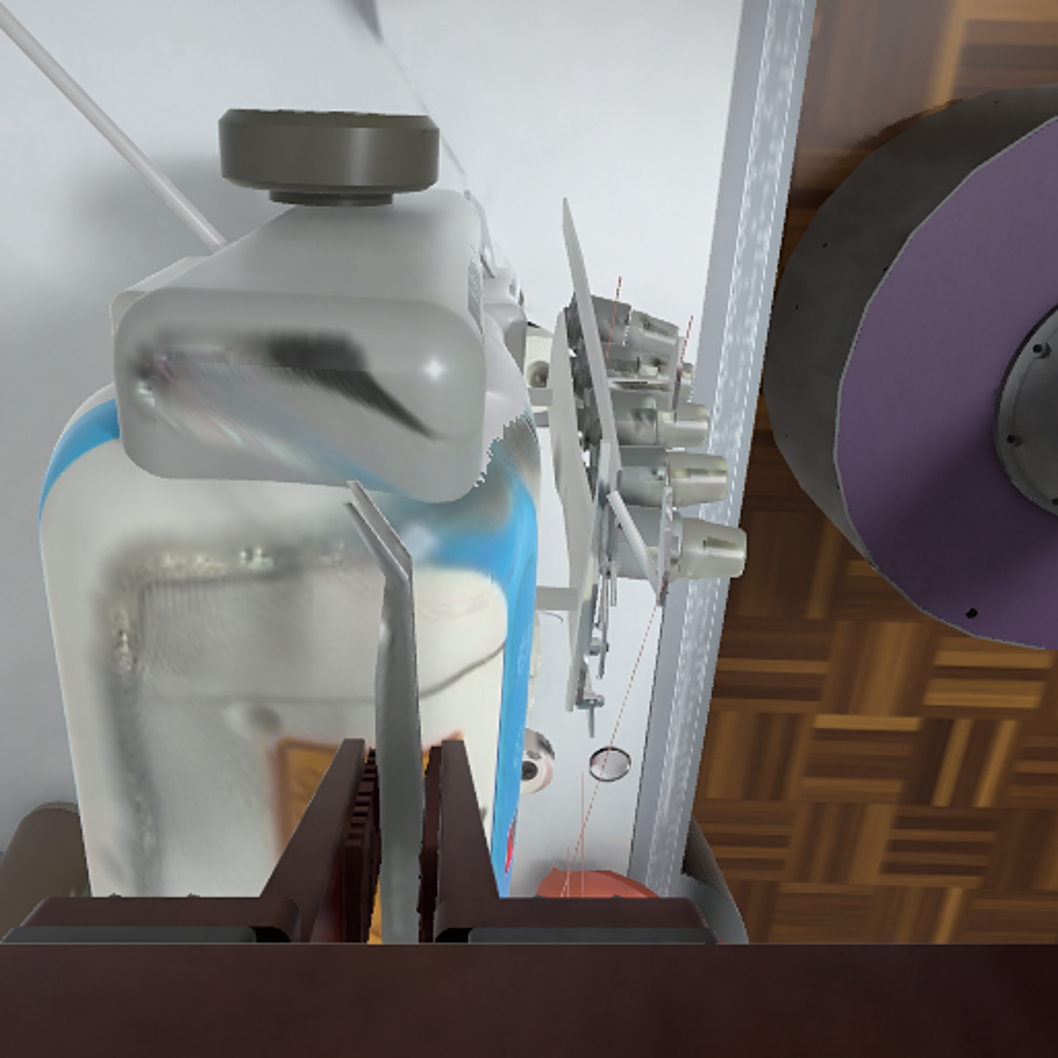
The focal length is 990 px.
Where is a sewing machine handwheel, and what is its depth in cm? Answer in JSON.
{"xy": [277, 155], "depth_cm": 31.3}
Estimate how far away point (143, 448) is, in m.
0.189
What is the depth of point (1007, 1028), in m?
0.073
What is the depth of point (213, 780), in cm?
21.0
